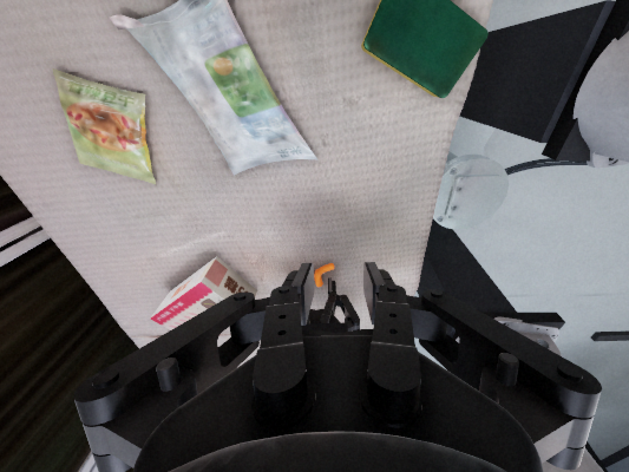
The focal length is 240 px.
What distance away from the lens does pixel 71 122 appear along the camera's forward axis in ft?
1.042

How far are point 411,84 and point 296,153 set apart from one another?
0.522ft

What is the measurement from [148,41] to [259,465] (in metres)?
0.365

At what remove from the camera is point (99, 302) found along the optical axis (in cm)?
74.4

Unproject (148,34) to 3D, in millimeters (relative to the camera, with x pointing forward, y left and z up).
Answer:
(265, 164, 203)

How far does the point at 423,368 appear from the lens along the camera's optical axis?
0.064 metres

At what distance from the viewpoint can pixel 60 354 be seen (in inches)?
25.39

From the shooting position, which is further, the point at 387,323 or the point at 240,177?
the point at 240,177

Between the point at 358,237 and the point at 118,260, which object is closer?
the point at 358,237

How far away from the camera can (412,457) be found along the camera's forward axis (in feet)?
0.074

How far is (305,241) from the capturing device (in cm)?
40.7

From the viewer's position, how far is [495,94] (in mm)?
384

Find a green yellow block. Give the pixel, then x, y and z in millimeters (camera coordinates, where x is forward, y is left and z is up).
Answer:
(446, 38), at (225, -132, 195)

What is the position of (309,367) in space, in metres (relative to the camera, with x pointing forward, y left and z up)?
(0.069, 0.001, -0.037)

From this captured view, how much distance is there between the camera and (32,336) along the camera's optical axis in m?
0.594

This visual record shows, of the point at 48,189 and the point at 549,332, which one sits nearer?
the point at 48,189

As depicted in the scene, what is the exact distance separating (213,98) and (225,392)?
0.298m

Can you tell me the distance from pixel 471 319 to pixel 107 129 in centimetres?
40.7
